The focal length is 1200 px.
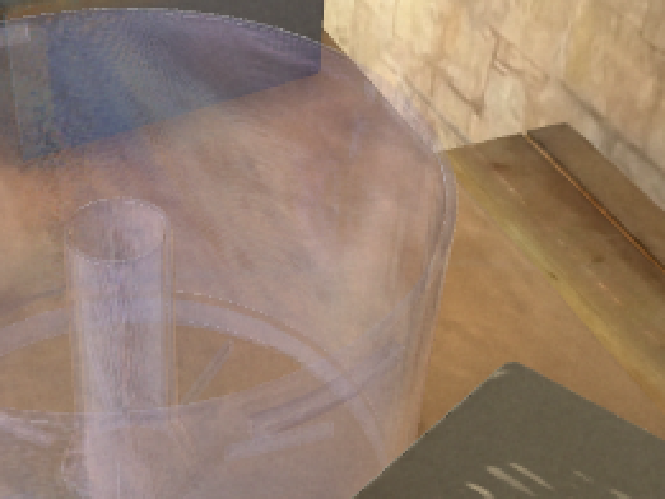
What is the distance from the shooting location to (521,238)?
88.0 centimetres

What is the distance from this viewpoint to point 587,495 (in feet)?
0.653

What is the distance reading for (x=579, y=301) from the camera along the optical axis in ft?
2.719

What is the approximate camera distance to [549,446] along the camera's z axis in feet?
0.683

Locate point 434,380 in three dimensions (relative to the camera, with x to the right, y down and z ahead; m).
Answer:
(0.024, 0.030, 0.283)

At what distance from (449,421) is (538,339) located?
9.4 centimetres

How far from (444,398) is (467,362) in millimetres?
14

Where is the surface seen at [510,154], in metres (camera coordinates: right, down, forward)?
(0.141, -0.076, 0.964)

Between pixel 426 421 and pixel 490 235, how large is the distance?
0.238 feet

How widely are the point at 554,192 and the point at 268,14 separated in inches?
23.52

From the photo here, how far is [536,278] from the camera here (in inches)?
12.38

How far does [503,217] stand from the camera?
2.945ft

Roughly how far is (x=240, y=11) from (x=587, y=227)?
58.4 cm

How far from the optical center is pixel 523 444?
0.207 metres

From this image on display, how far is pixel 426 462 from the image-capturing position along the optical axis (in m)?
0.196

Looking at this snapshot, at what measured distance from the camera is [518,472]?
7.87 inches

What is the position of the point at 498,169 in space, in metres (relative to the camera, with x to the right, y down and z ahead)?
(0.129, -0.063, 0.947)

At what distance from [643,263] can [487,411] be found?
68.0 cm
